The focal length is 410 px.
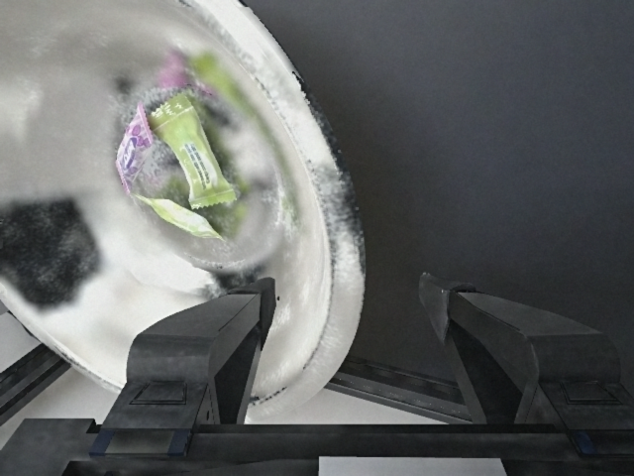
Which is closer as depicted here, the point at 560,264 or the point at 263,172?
the point at 560,264

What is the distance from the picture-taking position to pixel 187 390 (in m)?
0.093

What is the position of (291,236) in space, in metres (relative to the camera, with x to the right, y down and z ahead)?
(-0.015, -0.001, 0.245)

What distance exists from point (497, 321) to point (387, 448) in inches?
1.94

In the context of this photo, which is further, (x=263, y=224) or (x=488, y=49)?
(x=263, y=224)

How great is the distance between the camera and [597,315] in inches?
8.39

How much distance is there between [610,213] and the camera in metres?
0.190

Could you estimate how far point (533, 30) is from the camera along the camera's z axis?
0.555 ft

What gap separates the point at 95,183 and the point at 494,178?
0.814ft

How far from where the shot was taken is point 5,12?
0.182 meters

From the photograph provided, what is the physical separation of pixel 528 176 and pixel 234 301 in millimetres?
150

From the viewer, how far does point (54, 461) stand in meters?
0.080

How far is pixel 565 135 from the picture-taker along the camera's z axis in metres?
0.182

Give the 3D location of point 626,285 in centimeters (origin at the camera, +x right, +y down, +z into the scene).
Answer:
(15.1, 2.3, 20.1)

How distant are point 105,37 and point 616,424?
25.3 cm

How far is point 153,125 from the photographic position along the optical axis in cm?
23.6

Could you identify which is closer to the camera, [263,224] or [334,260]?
[334,260]
